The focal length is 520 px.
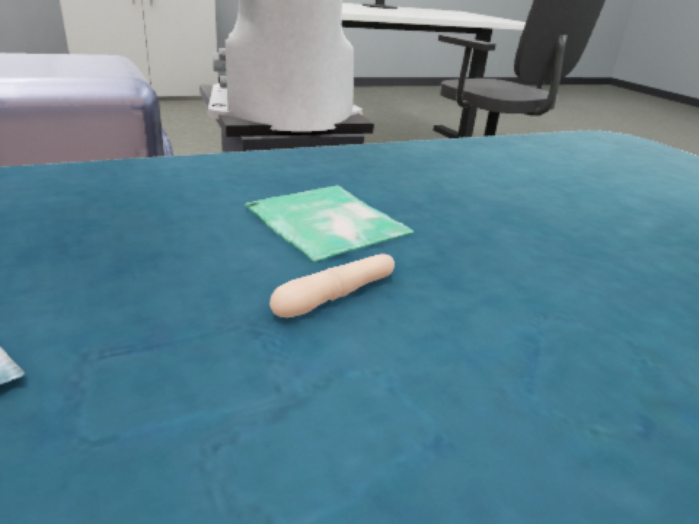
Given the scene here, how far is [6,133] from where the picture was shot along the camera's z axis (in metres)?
0.570

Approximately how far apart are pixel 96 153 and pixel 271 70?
23.6 cm

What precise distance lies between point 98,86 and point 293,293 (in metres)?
0.467

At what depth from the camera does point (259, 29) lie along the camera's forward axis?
1.773 feet

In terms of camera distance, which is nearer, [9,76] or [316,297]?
[316,297]

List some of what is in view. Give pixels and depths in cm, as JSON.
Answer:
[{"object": "peach rounded cylinder", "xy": [366, 268], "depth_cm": 30.3}, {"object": "green flat packet", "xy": [332, 220], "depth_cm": 37.4}]

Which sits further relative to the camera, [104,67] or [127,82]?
[104,67]

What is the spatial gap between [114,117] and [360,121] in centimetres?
28.4

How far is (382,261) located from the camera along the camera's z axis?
31.2cm

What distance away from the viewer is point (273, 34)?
0.537 m

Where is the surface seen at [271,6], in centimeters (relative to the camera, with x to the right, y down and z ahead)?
(-7.8, -25.6, 52.6)

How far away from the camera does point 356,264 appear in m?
0.303

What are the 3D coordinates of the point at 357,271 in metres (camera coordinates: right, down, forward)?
(0.005, 0.005, 0.298)

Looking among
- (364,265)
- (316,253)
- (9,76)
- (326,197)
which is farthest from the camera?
(9,76)

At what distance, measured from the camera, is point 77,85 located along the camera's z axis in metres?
0.590

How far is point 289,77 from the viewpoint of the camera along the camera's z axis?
55.3cm

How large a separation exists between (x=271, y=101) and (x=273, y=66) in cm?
3.5

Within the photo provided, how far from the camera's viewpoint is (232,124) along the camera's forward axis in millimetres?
557
